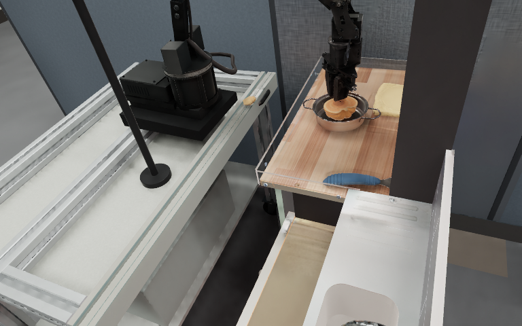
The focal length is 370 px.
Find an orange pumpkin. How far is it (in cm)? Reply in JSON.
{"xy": [334, 111], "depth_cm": 65.3}
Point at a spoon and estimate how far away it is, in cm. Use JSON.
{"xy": [353, 176], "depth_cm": 54.8}
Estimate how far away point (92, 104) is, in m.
0.880
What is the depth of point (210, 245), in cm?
89.7
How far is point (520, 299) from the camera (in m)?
0.906
